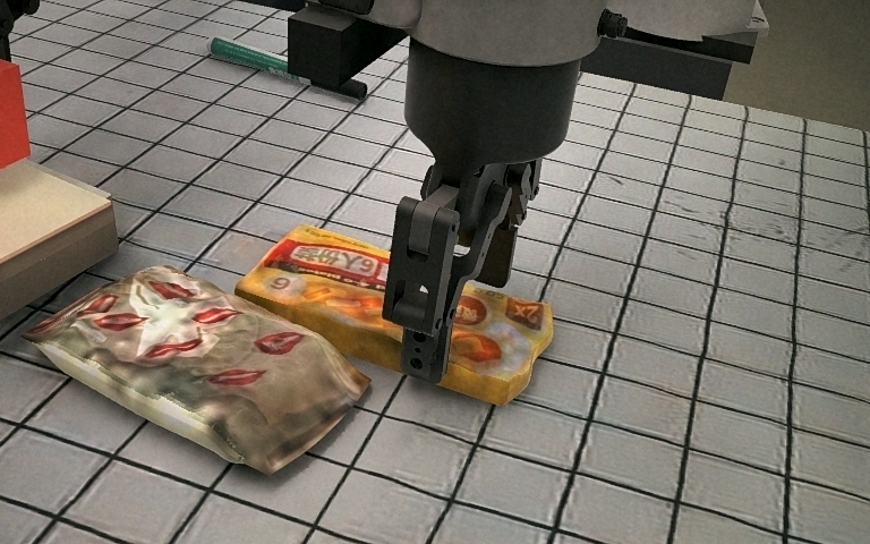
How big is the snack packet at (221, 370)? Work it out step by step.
Physical size ≈ 13.9 cm
Opposite edges: (80, 299), (332, 427)
Apparent size = √((332 - 80)² + (427 - 299)²) = 283 px
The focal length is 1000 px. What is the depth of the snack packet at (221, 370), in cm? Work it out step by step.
Distance from the camera = focal length × physical size / apparent size = 1000 × 13.9 / 283 = 49.1 cm
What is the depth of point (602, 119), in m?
0.787
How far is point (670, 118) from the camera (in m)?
0.803
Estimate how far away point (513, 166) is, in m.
0.472
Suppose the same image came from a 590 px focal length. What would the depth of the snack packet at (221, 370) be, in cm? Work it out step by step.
Distance from the camera = focal length × physical size / apparent size = 590 × 13.9 / 283 = 29.0 cm
